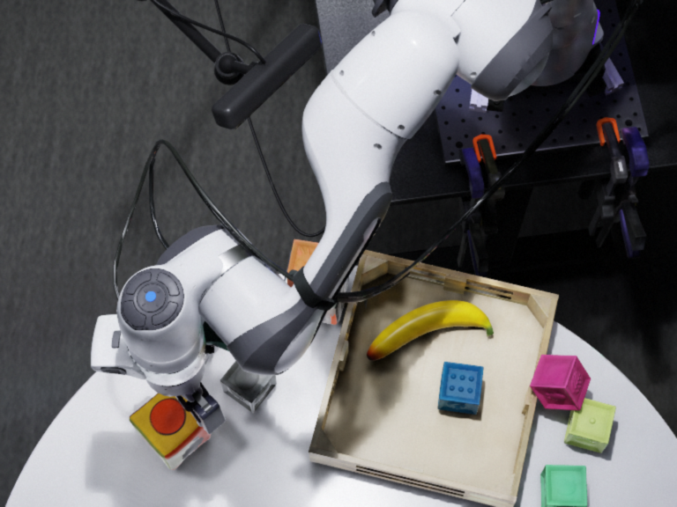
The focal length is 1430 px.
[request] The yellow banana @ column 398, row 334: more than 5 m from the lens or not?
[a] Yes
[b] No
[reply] [b]
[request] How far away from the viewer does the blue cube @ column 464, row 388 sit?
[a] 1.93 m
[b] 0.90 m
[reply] [a]
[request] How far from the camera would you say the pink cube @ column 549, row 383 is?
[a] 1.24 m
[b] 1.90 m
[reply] [b]
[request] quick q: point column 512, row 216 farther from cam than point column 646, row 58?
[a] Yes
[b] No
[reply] [a]
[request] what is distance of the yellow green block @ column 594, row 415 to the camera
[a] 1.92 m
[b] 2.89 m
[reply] [a]
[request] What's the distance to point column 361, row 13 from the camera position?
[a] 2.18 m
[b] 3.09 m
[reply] [a]
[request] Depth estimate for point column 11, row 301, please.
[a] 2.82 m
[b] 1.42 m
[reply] [a]
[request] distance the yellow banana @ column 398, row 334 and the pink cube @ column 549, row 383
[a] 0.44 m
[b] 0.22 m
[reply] [b]
